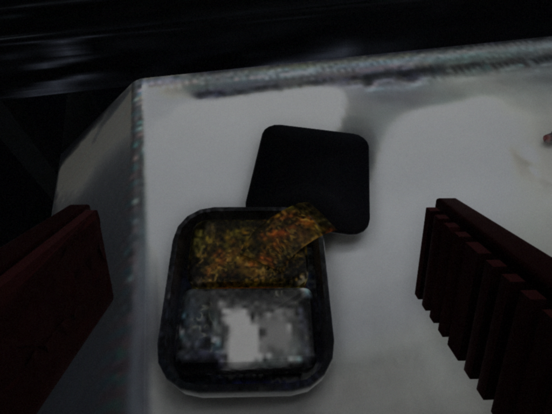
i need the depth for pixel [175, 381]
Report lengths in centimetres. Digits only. 7.7
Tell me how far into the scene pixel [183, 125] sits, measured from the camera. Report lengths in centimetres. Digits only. 13.4
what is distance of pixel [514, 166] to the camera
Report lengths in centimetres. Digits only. 12.7
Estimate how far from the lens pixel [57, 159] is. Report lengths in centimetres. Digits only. 71.0
